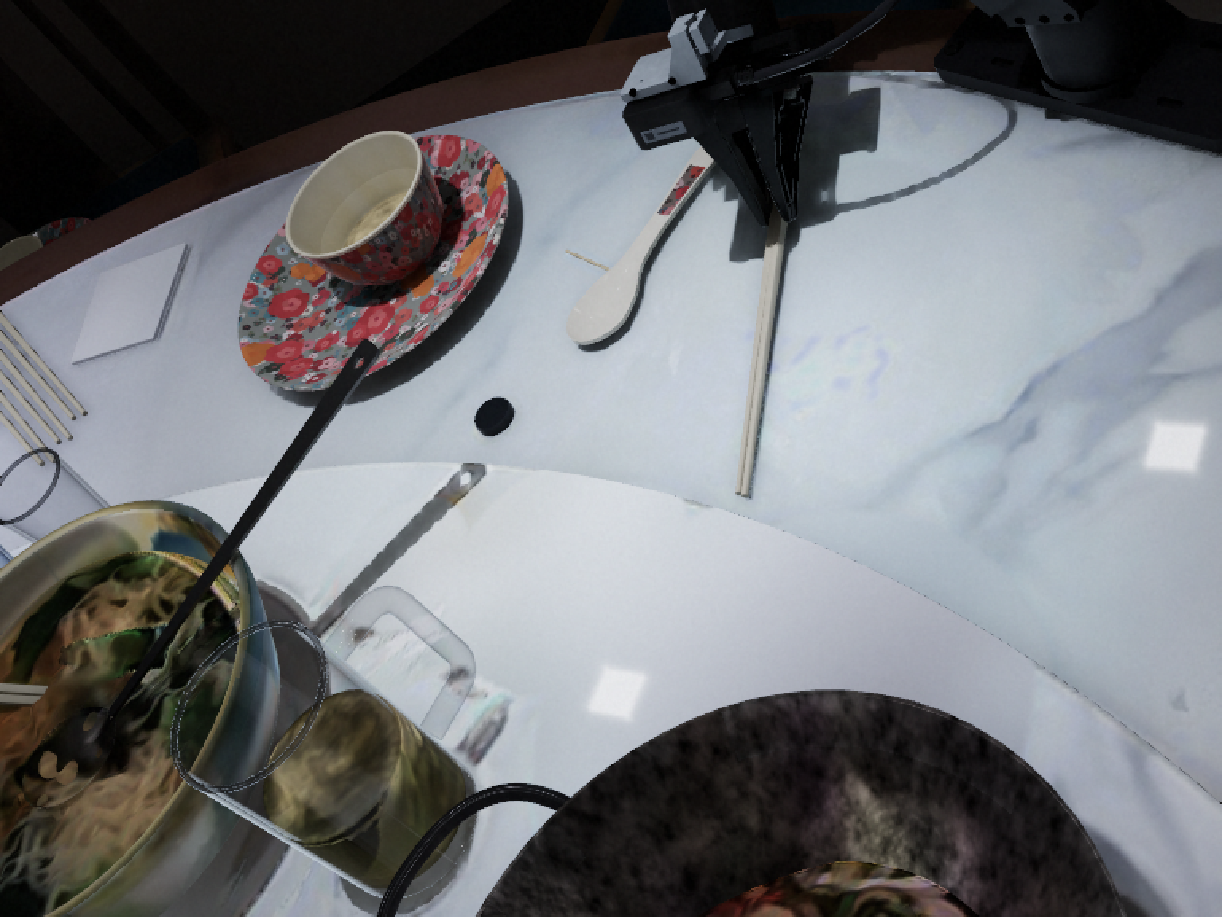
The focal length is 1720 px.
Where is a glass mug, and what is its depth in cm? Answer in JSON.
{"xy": [288, 772], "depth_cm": 72.0}
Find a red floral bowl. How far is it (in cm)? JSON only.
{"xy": [366, 183], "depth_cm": 116.4}
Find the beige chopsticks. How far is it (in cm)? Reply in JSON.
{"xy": [782, 238], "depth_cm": 97.5}
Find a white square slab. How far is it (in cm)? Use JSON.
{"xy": [134, 303], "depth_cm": 128.5}
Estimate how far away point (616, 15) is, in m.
1.705
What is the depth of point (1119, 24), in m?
0.875
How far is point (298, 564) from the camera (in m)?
0.984
